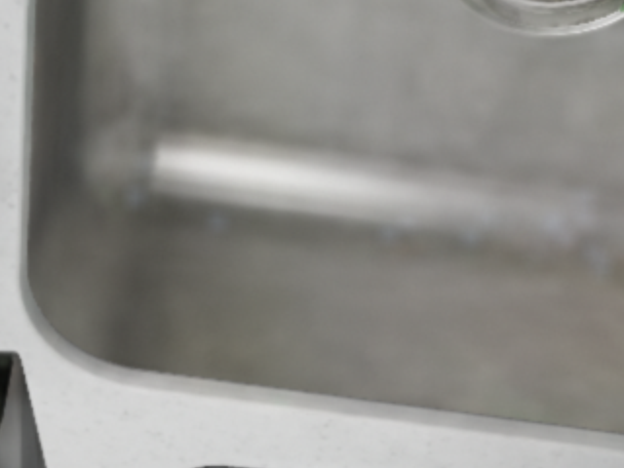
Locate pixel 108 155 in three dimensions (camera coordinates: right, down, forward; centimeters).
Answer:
(-9.5, -3.7, 57.7)

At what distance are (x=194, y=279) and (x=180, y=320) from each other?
1.17 inches

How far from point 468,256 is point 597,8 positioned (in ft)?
0.429

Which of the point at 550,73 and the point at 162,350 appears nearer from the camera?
the point at 162,350

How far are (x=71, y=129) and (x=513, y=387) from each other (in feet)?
0.736

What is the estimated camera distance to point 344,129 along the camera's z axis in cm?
57.7

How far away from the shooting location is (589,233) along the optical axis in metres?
0.594

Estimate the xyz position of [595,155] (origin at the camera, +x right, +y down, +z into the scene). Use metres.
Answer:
(0.135, -0.037, 0.579)

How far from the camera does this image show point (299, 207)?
0.587m

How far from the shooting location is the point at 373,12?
544 millimetres

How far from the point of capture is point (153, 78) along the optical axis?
566 mm

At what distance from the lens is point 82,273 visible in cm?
53.0

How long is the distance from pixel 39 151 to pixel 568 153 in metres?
0.245

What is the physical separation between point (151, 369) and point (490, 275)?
17.4 cm

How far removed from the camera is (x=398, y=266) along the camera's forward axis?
22.66 inches

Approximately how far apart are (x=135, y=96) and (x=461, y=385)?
19.9cm

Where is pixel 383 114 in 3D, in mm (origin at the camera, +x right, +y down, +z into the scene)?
(33, -56, 572)

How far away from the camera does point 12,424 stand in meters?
0.121

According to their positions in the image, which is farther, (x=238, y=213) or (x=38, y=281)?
(x=238, y=213)

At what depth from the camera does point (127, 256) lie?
1.818ft
